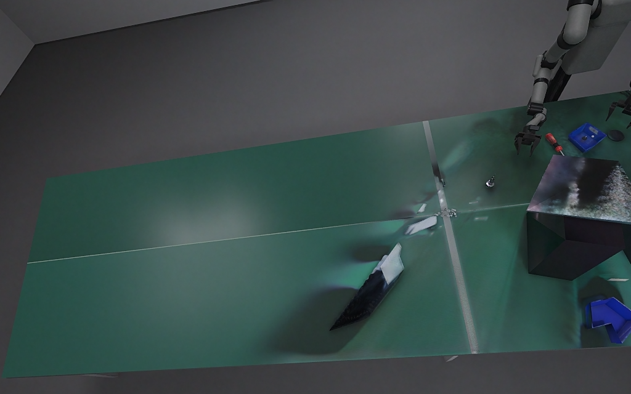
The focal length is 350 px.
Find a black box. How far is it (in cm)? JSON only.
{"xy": [561, 236], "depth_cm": 120.9}
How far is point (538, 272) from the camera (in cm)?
144.2
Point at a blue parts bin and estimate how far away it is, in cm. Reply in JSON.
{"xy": [600, 316], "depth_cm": 135.0}
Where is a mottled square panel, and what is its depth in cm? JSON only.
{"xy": [585, 188], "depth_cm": 123.9}
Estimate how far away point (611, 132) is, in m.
1.731
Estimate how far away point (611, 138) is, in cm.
171.8
